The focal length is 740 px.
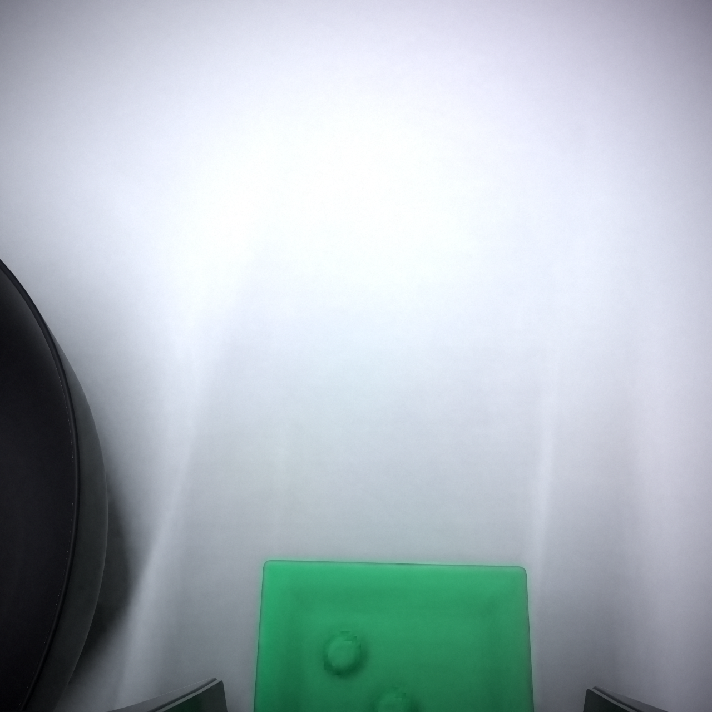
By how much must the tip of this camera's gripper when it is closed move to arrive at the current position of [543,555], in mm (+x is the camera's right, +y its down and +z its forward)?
(42, -16, 49)

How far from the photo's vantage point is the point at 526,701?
13.9 centimetres

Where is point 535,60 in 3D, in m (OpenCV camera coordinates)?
(0.063, -0.103, 0.257)

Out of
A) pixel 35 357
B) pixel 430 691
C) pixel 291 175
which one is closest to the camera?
pixel 430 691

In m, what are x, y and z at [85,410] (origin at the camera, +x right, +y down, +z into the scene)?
(-0.062, 0.012, 0.168)

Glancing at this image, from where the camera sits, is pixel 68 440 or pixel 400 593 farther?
pixel 68 440

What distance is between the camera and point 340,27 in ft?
0.880

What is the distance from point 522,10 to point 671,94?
0.061m

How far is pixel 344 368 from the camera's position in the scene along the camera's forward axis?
22.4 centimetres

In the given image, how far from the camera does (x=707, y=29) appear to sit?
0.843 ft

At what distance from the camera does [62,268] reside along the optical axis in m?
0.242

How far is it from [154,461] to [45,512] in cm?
3.2

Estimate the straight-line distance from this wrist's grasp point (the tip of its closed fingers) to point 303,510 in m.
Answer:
0.068

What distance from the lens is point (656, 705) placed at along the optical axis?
18.8 cm

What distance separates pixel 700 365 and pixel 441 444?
80 mm

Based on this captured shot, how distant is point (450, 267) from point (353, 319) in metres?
0.035

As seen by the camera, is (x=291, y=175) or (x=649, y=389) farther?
(x=291, y=175)

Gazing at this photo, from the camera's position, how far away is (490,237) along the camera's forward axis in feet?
0.773

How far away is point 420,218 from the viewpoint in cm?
23.9

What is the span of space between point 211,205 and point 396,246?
6.4cm

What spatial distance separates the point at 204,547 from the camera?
209mm

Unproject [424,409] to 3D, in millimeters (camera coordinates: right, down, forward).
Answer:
(20, 16, 218)

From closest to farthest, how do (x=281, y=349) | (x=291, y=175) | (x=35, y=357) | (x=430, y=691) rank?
(x=430, y=691), (x=35, y=357), (x=281, y=349), (x=291, y=175)

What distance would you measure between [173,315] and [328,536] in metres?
0.085

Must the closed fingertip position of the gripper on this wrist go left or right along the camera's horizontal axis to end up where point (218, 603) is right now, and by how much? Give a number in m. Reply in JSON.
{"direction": "left", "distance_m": 0.048}
